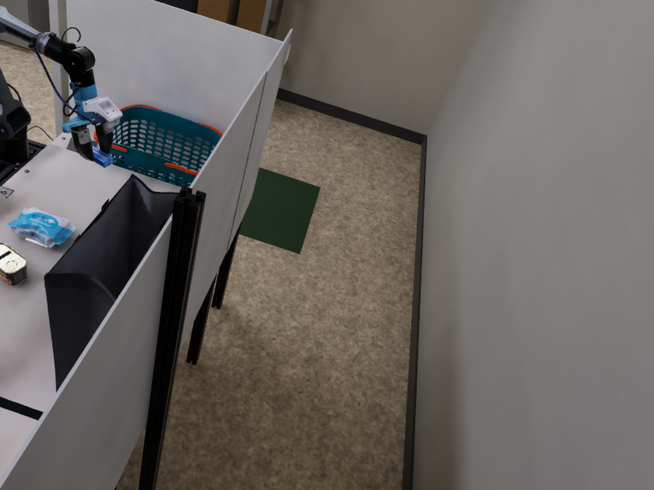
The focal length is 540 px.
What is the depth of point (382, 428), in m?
2.085
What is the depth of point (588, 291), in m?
1.191
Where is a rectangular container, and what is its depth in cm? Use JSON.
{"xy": [7, 262], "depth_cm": 122.7}
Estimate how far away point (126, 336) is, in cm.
83.0
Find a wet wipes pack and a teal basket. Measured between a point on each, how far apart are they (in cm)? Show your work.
Wet wipes pack: at (40, 225), depth ≈ 132.1 cm
Teal basket: at (129, 150), depth ≈ 162.7 cm
Offset in the image plane ≈ 25.4 cm
Depth offset = 162.7 - 132.1 = 30.6 cm
Total distance = √(offset in the image plane² + depth offset²) = √(25.4² + 30.6²) = 39.8 cm
